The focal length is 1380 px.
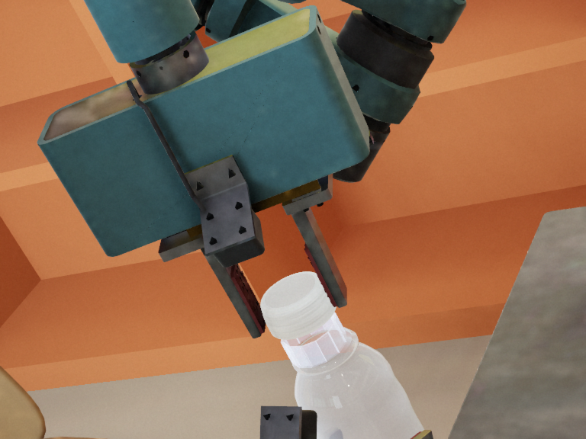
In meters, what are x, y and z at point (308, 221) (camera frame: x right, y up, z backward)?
(0.008, -0.001, -0.726)

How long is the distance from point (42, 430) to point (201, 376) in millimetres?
874

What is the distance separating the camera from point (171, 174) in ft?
2.300

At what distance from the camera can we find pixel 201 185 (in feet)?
2.290

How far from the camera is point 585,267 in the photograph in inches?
42.10

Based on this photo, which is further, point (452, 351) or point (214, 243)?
point (452, 351)

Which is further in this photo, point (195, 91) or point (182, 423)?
point (182, 423)

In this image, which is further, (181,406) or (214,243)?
(181,406)

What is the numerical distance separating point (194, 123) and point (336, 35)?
22.1 cm

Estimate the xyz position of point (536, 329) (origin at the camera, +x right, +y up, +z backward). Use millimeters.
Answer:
(181, -82, -1027)

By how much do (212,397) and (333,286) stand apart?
193.4 centimetres

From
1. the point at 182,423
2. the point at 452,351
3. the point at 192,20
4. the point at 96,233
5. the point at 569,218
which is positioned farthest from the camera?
the point at 182,423

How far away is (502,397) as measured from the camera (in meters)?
0.974

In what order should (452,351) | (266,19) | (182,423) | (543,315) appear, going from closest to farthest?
(266,19)
(543,315)
(452,351)
(182,423)

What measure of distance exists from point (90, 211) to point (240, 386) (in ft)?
6.404

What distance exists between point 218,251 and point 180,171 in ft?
0.150

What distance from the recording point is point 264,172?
69.9 centimetres

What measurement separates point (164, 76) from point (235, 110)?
39mm

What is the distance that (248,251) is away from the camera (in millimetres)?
688

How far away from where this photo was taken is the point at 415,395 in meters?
2.363

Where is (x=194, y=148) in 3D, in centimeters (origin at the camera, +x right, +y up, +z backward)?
(-5.0, 3.6, -69.3)

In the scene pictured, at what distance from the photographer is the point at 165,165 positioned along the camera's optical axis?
698 mm

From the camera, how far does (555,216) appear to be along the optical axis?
1154 millimetres
